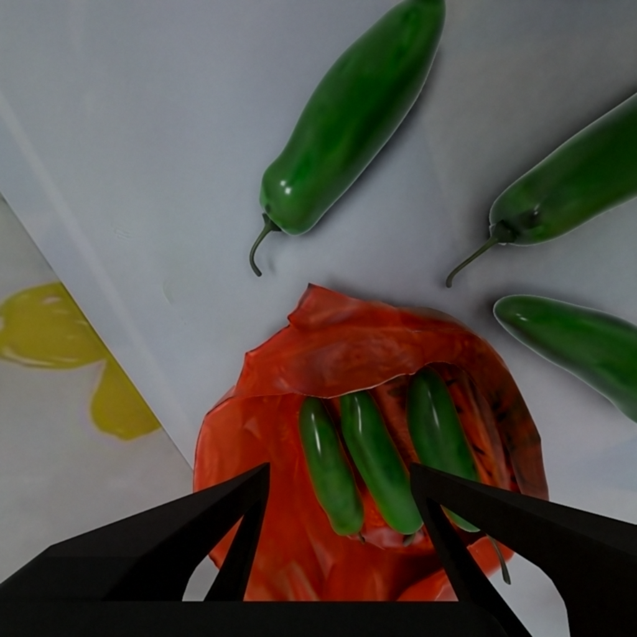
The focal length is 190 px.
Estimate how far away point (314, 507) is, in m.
0.198
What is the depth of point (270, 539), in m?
0.153
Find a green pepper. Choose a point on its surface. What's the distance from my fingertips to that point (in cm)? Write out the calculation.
Where the fingertips would meet: at (339, 475), depth ~ 9.4 cm
Green pepper: at (363, 449), depth ~ 13.5 cm
Forward = object depth - fingertip depth = 13.5 - 9.4 = 4.1 cm
Right of the fingertips ~ 2.2 cm
Down from the fingertips ~ 1.5 cm
Distance = sqrt(forward**2 + right**2 + down**2) = sqrt(4.1**2 + 2.2**2 + 1.5**2) = 4.9 cm
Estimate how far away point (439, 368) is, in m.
0.139
